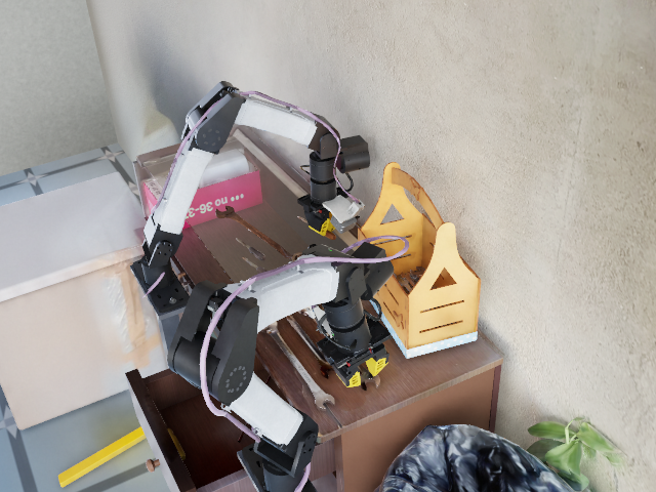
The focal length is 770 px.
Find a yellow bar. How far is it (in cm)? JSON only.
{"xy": [64, 478], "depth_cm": 255.8}
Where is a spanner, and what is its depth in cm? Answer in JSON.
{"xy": [270, 328], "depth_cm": 152.3}
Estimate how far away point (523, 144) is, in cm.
123.3
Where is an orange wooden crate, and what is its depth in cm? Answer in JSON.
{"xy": [409, 322], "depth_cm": 138.5}
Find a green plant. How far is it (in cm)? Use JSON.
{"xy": [554, 450], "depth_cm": 133.4}
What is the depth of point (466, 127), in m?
1.36
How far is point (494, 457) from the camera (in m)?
1.32
